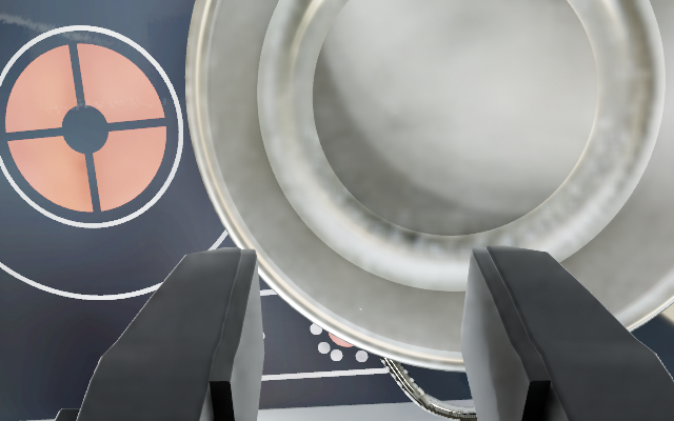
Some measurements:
So how far is point (442,285) from point (233,347)?
A: 5.1 centimetres
B: 10.9 centimetres
B: 10.9 centimetres
Point (364,386) — depth?
A: 19.1 centimetres
B: 12.6 centimetres
A: 19.1 centimetres
Please tell me the depth of point (663,65) as seen from the camera.
A: 7.7 centimetres
B: 16.0 centimetres
C: 3.7 centimetres
D: 33.4 centimetres
B: 16.0 centimetres
In three-dimensional space, how far apart are point (364,386) and point (333,171)?
A: 6.8 centimetres
B: 14.7 centimetres
C: 31.7 centimetres
A: 6.8 centimetres
In this picture, how far from the camera is point (442,285)?
A: 28.7 centimetres
B: 17.6 centimetres
B: 17.6 centimetres
camera to point (44,403) distance pls
A: 32.3 centimetres
B: 7.9 centimetres
C: 20.2 centimetres
D: 12.6 centimetres
C: 20.2 centimetres
What's the distance from my viewpoint to point (233,347)?
A: 5.3 centimetres
B: 7.7 centimetres
C: 2.5 centimetres
D: 3.6 centimetres
B: 7.7 centimetres
